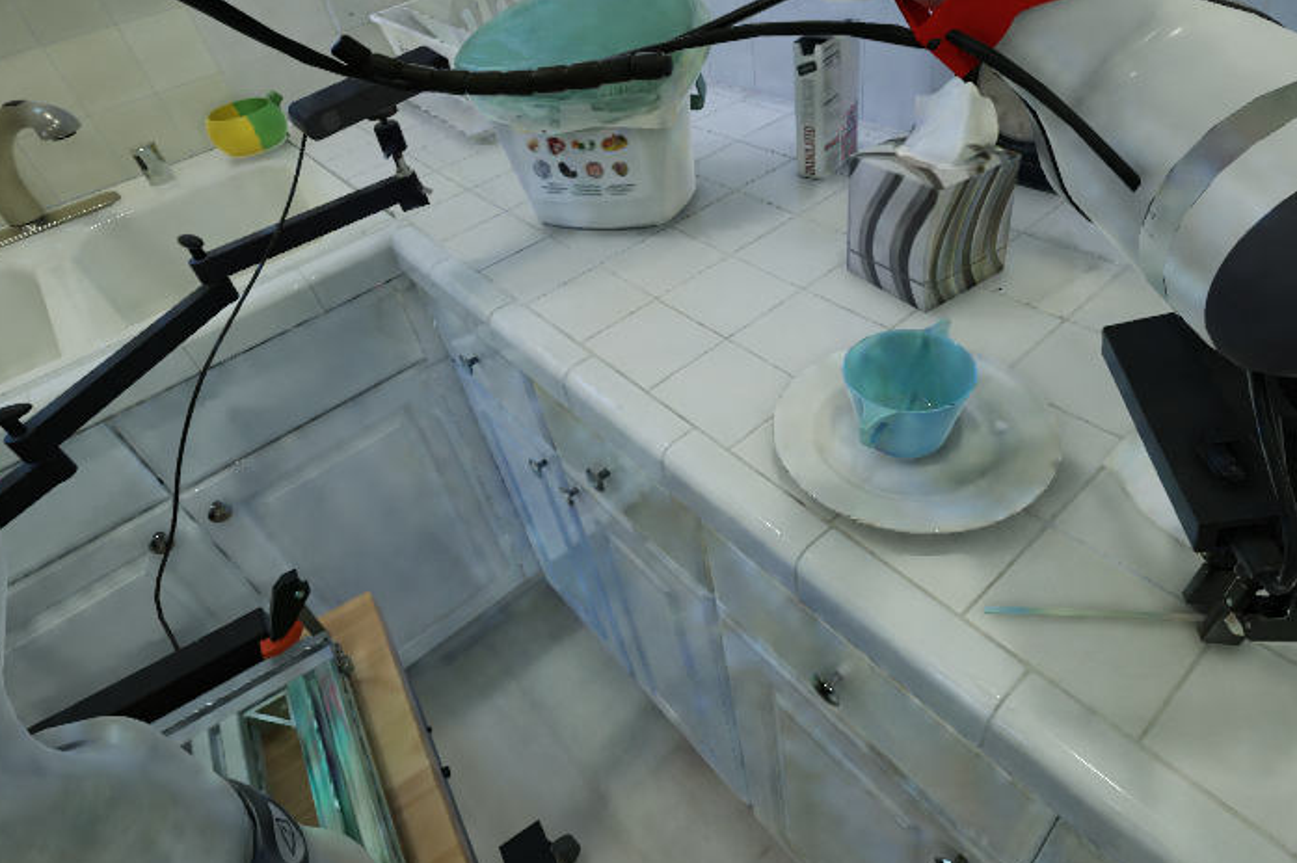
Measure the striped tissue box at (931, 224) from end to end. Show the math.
Real size ≈ 15.6 cm
Edges: (848, 211), (1008, 236)
Apparent size = √((1008 - 848)² + (236 - 211)²) = 162 px
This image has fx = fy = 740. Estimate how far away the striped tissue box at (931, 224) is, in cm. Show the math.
Depth = focal length × real size / apparent size = 740 × 15.6 / 162 = 71.3 cm
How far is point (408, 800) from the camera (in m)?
0.566
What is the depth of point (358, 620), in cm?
69.8
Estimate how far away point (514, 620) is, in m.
1.617
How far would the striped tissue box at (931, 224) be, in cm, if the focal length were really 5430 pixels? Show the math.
Depth = focal length × real size / apparent size = 5430 × 15.6 / 162 = 522.9 cm
